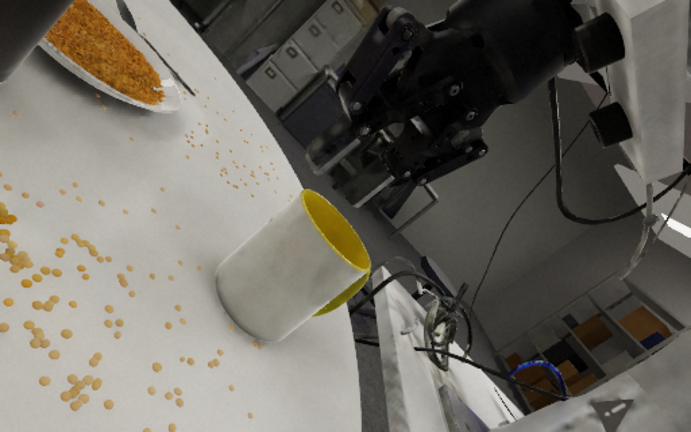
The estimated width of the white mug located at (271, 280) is 126 mm.
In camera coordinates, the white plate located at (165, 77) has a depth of 480 mm.
